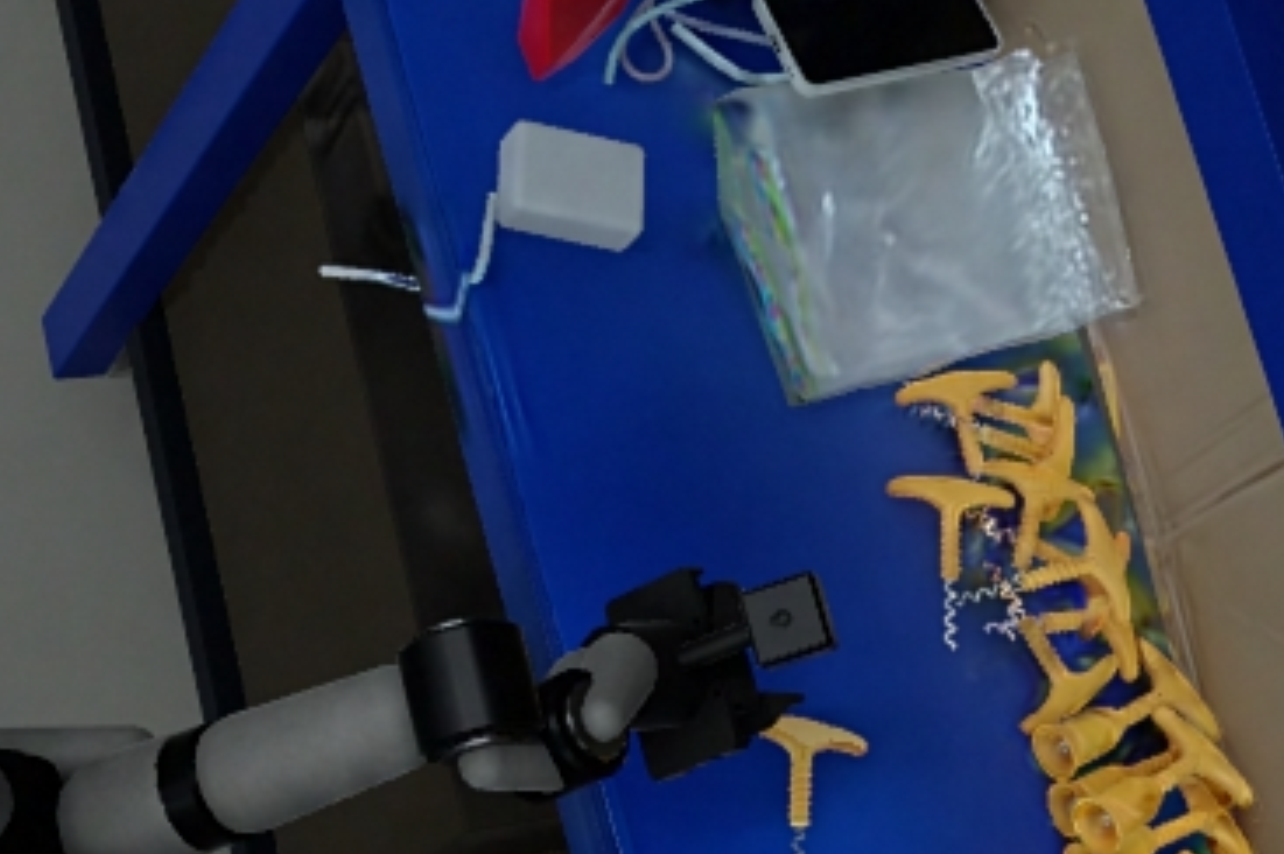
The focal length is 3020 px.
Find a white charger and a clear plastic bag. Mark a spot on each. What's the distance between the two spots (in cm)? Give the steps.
White charger: at (600, 183), depth ≈ 180.3 cm
Clear plastic bag: at (921, 187), depth ≈ 192.4 cm
Offset across the image ≈ 20.1 cm
Depth offset = 192.4 - 180.3 = 12.1 cm
Distance = √(offset across the image² + depth offset²) = √(20.1² + 12.1²) = 23.5 cm
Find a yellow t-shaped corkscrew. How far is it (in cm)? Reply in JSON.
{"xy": [813, 740], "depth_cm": 174.7}
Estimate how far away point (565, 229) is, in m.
1.800
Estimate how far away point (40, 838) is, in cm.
154.9
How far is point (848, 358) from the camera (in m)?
1.864
